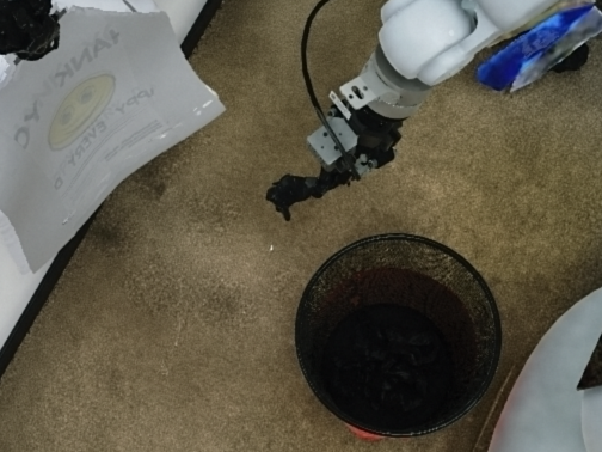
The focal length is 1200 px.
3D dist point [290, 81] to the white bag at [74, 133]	1.5 ft
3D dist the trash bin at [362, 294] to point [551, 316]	0.9 ft
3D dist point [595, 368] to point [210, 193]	2.8 ft
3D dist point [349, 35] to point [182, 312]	1.6 ft
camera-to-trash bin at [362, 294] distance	5.2 ft
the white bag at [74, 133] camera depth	4.5 ft
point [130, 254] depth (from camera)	5.5 ft
